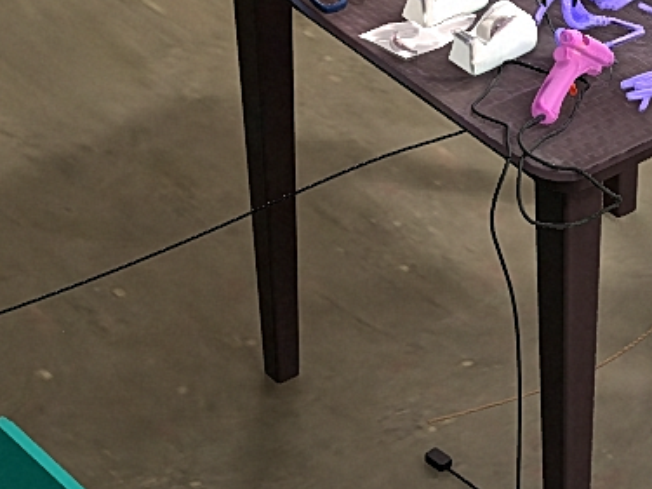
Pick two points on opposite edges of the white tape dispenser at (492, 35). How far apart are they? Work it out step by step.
Actual span ≈ 10.4 cm
Endpoints: (448, 56), (531, 18)
Span in the image = √((531 − 448)² + (56 − 18)²) = 91 px
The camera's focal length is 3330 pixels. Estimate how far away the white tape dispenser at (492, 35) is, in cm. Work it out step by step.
Distance = focal length × actual span / span in the image = 3330 × 10.4 / 91 = 380.6 cm
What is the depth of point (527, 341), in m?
4.486
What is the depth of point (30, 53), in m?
5.133
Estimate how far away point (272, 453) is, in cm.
431.4
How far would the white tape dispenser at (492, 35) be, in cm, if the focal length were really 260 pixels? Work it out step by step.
Distance = focal length × actual span / span in the image = 260 × 10.4 / 91 = 29.7 cm
